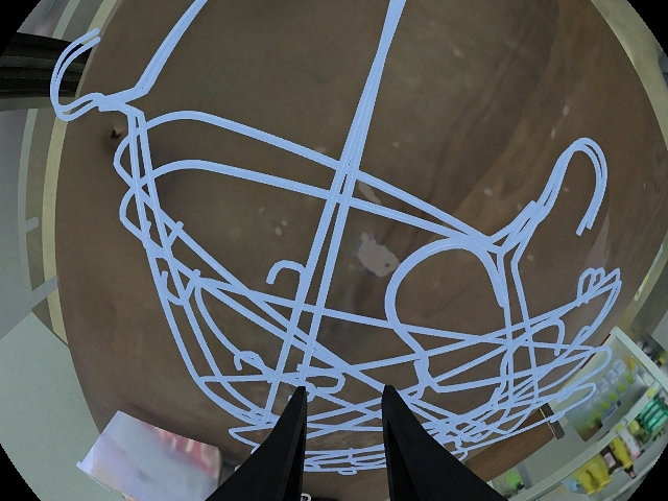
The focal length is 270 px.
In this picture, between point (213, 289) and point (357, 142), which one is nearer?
point (357, 142)

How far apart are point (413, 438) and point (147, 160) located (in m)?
0.176

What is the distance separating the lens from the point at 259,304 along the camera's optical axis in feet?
0.507

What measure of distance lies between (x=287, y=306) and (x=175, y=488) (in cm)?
29.1

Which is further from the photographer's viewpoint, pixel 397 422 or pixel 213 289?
pixel 213 289

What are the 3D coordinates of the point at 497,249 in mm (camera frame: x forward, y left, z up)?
(136, -96, 0)

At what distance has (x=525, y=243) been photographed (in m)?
0.135

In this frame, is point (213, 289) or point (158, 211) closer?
point (158, 211)

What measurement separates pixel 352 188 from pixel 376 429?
22.7 cm

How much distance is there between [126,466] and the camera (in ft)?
0.584

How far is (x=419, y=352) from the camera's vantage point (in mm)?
129

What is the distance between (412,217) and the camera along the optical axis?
0.432 feet

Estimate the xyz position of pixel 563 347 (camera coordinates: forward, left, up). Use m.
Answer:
(0.192, -0.239, -0.101)

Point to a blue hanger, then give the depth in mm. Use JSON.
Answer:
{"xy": [456, 243], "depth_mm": 98}

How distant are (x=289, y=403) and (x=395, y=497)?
57 millimetres

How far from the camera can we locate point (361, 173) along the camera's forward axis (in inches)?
5.05

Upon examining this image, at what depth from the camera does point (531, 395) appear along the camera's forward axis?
0.221m

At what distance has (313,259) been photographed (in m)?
0.131
